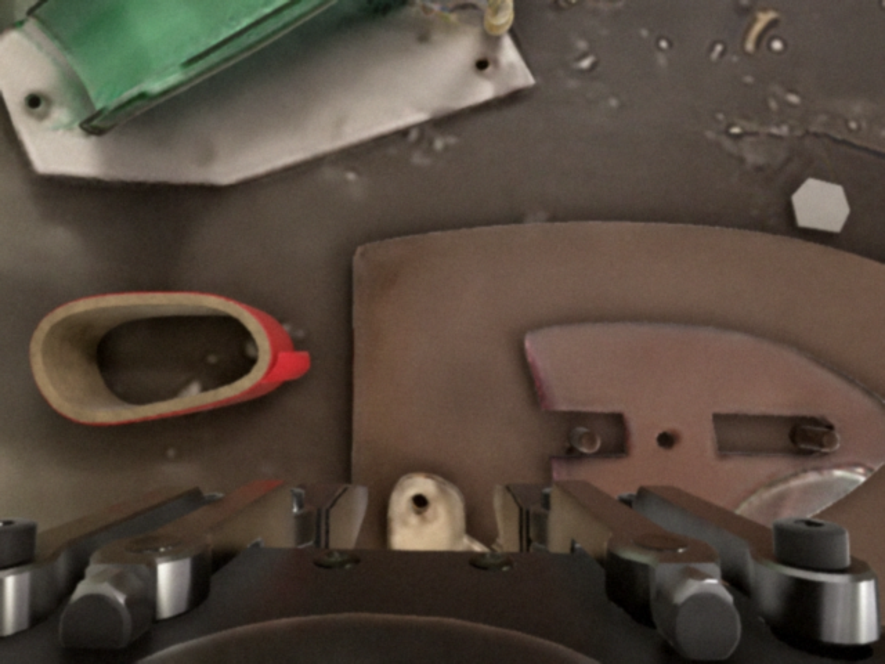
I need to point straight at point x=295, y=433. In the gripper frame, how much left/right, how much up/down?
46 mm left and 17 mm up.
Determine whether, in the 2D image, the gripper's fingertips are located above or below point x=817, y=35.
Below.
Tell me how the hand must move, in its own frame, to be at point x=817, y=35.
137 mm right, 156 mm up and 17 mm forward.
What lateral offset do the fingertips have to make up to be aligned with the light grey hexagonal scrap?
135 mm right.
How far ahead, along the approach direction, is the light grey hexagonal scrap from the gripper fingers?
14 mm.
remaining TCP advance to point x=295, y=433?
17 mm.
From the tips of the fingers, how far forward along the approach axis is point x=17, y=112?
5 mm.
